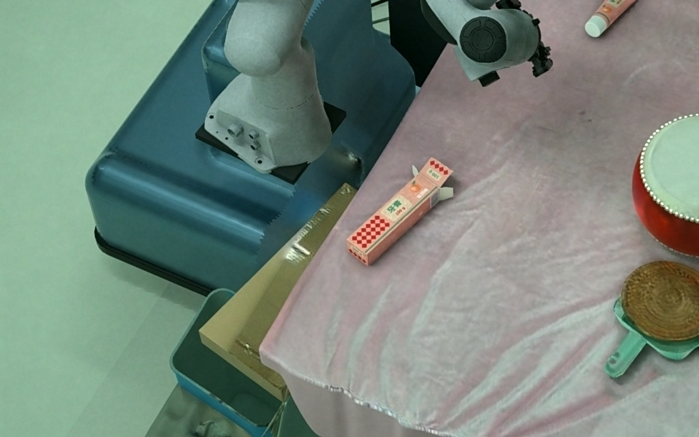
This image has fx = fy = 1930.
(1) Of the point at (192,47) and the point at (383,250), which one is farther from the camera?
Solution: the point at (192,47)
(2) what depth is the toothpaste tube @ (608,15) at
Measure in feet.
Solution: 11.2 feet
(3) From this vantage point, how far off is the toothpaste carton @ (414,207) in feet?
Solution: 10.5 feet
(4) Say whether the brown woven round coaster @ (675,287) sits closer to the lens than the point at (104,249) does.
Solution: yep
(5) Compared with the point at (113,175), is the point at (586,291) farther from the camera?
Solution: nope
(6) Depth reading at the point at (571,48) in feet?
Solution: 11.2 feet
(7) Estimate the distance from the camera to the point at (635,251). Measure in feet.
Solution: 10.4 feet
